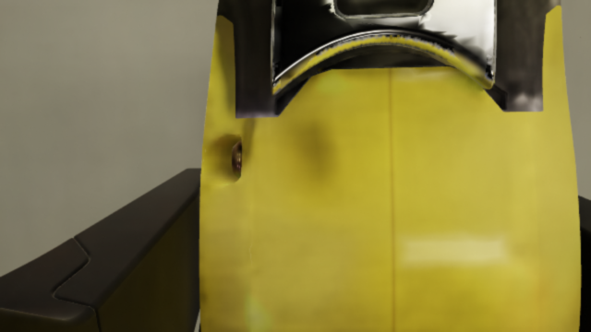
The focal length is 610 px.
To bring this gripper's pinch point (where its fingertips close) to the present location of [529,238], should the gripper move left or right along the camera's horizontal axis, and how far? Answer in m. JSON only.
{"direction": "right", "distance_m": 0.017}

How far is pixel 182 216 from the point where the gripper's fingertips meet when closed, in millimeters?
34

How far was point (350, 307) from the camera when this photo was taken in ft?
0.211

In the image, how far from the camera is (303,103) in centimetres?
6.7

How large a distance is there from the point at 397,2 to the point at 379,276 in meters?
0.029

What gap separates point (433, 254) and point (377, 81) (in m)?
0.019

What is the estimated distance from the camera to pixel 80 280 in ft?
0.209

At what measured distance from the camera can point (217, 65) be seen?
71mm

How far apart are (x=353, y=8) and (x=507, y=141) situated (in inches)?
0.86

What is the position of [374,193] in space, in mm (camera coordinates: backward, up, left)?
(-65, -3, -8)

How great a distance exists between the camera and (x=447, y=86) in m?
0.066

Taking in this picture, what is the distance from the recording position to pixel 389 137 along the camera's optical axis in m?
0.066

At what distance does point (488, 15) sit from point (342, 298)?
0.108 feet

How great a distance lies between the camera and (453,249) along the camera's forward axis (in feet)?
0.209

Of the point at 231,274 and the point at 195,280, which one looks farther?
the point at 195,280

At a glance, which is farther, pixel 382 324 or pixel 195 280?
pixel 195 280

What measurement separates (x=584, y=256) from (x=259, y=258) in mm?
43

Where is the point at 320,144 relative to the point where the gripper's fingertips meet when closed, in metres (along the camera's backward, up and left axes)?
(0.045, 0.008, 0.005)

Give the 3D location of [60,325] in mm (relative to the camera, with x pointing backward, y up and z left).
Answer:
(-52, -14, 20)

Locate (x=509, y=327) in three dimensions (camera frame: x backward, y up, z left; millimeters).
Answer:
(-64, -17, -23)

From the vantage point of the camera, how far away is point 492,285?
6.4cm

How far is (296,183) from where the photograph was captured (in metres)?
0.066
